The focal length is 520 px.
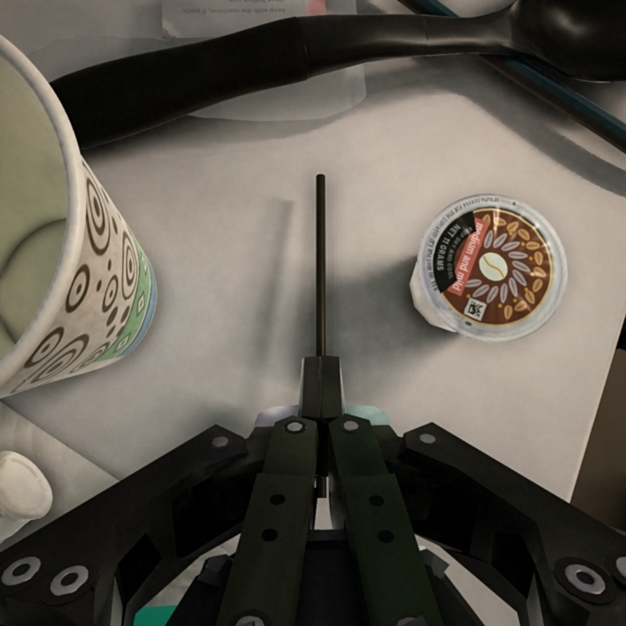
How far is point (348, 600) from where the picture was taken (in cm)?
9.2

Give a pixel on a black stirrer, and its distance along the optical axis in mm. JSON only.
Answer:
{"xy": [318, 200], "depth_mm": 200}

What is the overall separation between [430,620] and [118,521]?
2.44 inches

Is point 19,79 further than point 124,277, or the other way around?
point 124,277

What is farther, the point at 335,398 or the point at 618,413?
the point at 618,413

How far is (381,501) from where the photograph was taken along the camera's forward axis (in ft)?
0.338

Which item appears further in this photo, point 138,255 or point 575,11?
point 575,11

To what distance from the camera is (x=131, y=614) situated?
11.0 cm

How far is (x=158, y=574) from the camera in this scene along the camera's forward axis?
116 mm

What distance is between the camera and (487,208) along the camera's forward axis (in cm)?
17.3

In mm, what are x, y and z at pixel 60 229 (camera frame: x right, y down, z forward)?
(-97, -32, 200)

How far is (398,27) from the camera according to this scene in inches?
7.64

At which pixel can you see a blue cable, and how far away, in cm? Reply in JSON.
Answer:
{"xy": [506, 64], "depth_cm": 21.2}

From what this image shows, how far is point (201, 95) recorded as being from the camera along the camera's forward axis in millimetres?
193

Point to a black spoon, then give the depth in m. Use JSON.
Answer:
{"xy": [117, 104], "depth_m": 0.196}

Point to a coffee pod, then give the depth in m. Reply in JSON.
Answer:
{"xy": [476, 276], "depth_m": 0.170}

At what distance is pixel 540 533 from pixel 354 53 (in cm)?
16.7

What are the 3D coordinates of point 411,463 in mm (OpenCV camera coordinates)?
(24, 36, 125)

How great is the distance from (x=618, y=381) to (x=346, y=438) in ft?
3.817

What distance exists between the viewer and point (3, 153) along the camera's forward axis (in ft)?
0.509

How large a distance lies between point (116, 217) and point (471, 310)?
4.38 inches
